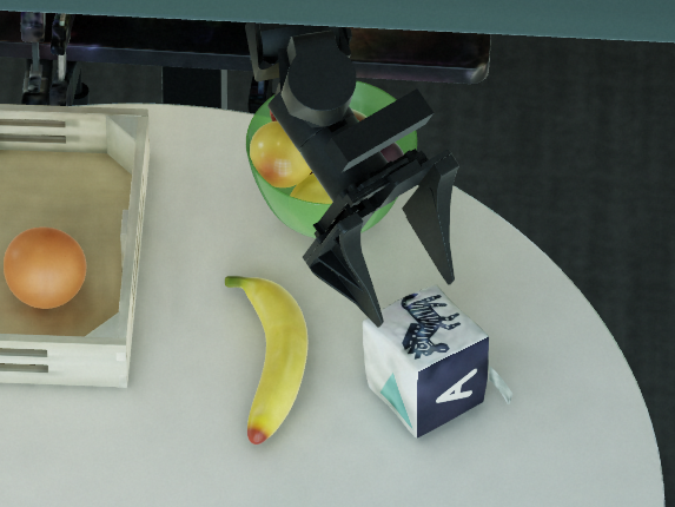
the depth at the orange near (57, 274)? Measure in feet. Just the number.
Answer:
13.8
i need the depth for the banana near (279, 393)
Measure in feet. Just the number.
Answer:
13.6
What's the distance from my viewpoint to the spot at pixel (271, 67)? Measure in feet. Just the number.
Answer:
13.4
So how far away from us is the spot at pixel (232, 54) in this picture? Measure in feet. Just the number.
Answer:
14.7
